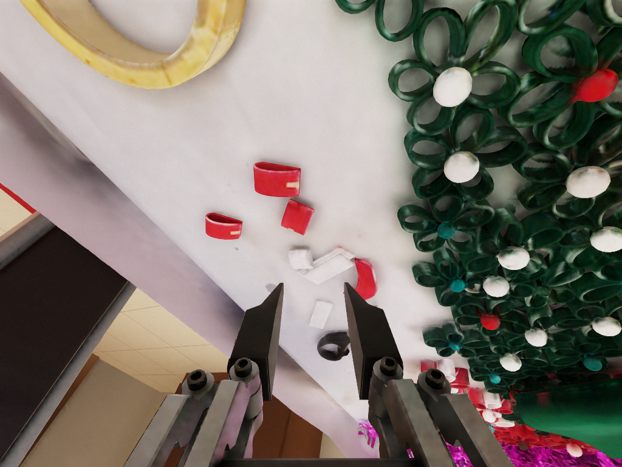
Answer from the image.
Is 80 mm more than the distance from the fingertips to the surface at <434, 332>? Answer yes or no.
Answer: No
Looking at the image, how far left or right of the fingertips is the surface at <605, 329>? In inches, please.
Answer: Something like 7.2 in to the right.
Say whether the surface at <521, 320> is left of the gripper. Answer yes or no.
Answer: No
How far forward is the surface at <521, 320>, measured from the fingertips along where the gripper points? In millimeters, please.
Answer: Around 36 mm to go.
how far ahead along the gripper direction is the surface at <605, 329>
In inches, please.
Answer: 0.4 in forward.
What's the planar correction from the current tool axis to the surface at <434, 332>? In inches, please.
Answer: The gripper should go 4.1 in to the right and 3.3 in down.
